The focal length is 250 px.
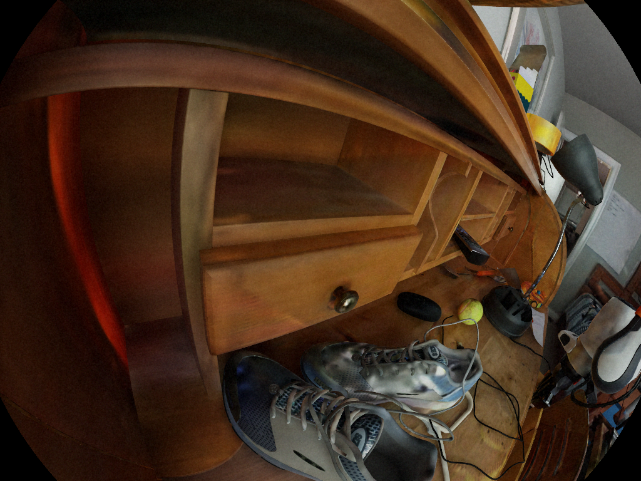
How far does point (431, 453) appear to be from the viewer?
6.07 inches

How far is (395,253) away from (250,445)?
0.824ft

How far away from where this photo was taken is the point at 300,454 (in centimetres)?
16.6

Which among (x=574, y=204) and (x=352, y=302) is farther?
(x=574, y=204)

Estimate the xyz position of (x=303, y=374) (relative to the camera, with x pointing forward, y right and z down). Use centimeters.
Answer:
(27.5, -2.1, 16.8)

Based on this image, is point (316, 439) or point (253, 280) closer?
point (253, 280)

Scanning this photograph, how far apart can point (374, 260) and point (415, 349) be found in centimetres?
17.0

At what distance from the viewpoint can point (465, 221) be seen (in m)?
0.55

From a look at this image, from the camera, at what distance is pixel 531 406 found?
336 millimetres

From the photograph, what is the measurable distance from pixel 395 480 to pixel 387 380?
13.2 centimetres

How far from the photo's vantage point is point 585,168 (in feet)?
0.92

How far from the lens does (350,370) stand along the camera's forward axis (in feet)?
0.89

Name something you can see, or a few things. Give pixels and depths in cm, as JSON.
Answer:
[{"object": "grey desk lamp", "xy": [502, 299], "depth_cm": 54.0}, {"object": "small drawer", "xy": [250, 307], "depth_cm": 14.2}, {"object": "black computer mouse", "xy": [432, 309], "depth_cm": 46.6}, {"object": "white paper sheet", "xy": [539, 326], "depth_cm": 54.7}, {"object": "grey blue sneaker", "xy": [253, 387], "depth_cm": 22.0}]

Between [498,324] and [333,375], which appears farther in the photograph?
[498,324]

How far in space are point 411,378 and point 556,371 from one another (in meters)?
0.44

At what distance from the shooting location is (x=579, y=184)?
311 mm

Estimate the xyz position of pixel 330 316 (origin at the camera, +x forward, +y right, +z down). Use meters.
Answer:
(0.212, 0.009, 0.068)

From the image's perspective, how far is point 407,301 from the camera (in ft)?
1.58
